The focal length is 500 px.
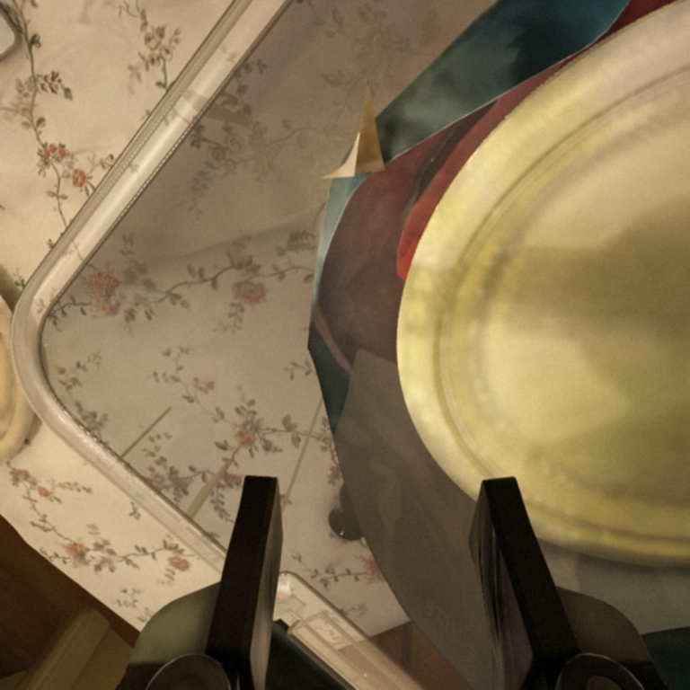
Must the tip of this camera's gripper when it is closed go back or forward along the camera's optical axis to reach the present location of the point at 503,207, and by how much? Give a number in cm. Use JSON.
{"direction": "forward", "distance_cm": 6.9}

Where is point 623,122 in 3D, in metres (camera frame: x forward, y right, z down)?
(0.166, 0.091, -0.073)

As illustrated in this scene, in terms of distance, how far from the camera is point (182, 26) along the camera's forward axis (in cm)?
34.1

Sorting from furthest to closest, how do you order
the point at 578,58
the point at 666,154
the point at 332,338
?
1. the point at 332,338
2. the point at 666,154
3. the point at 578,58

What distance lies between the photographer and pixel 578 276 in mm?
205

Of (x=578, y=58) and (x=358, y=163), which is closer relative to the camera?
(x=578, y=58)

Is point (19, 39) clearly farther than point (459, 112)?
Yes

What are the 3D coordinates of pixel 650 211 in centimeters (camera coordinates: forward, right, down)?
(18.7, 11.3, -4.9)

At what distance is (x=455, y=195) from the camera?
17.9 centimetres

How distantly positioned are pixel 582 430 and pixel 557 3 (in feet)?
0.59

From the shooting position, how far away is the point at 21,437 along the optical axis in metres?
0.46

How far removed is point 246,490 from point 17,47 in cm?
42.2

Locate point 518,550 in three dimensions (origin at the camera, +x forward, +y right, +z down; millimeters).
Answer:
(91, 31, 37)

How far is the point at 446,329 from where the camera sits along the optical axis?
21.4 centimetres

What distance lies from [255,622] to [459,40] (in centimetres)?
18.2

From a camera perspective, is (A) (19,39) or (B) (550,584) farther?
(A) (19,39)

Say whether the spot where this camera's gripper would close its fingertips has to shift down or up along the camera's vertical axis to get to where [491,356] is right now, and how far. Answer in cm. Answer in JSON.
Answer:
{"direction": "up", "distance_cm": 2.9}

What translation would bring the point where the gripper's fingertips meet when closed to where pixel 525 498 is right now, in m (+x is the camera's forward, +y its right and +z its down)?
(0.143, 0.085, 0.044)

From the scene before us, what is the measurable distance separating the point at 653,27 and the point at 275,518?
167 millimetres

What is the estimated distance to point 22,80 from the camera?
0.37m

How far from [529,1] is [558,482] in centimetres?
21.2

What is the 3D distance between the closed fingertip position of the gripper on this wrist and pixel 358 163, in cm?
12.7

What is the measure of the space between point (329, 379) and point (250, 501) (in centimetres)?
15.5

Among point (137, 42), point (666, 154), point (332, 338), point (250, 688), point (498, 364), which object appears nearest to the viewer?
point (250, 688)

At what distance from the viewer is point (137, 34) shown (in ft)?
1.14

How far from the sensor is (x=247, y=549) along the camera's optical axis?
9.0 centimetres

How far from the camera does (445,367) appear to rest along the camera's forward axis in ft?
0.74
